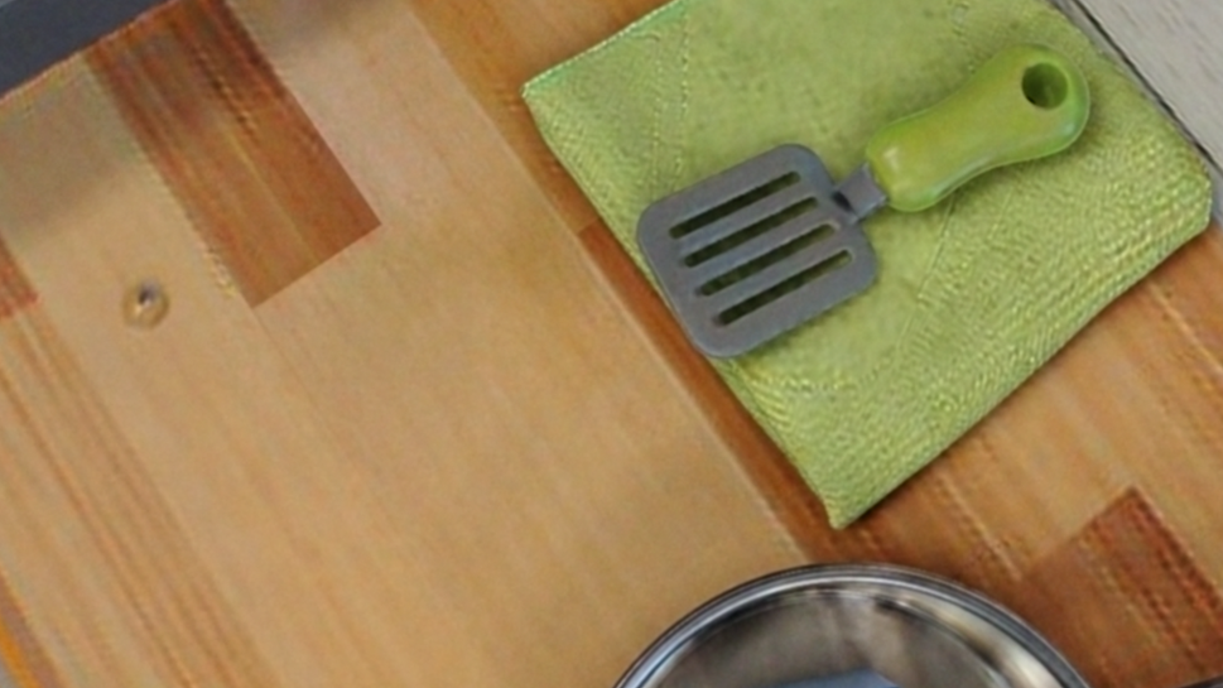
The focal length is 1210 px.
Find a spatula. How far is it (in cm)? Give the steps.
Pixel: (934, 160)
Opposite edges: (664, 295), (1086, 84)
Apparent size = √((1086 - 664)² + (295 - 84)²) = 472 px
True size ≈ 9.0 cm
Distance = focal length · true size / apparent size = 1210 · 9.0 / 472 = 23.1 cm
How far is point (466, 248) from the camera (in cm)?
24.5
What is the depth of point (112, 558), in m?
0.23
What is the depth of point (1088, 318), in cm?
24.0
